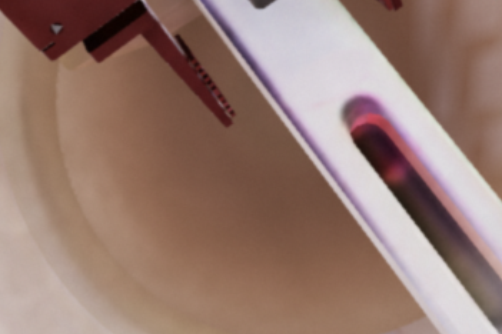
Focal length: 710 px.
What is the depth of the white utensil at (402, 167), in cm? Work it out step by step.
True size ≈ 5.0 cm
Edge pixels: (349, 211), (446, 133)
Size in the image = √((446 − 349)² + (211 − 133)²) = 124 px
Distance from the camera = focal length × true size / size in the image = 710 × 5.0 / 124 = 28.6 cm
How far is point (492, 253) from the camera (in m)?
0.276
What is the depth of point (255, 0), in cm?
23.0
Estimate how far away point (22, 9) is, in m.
0.235
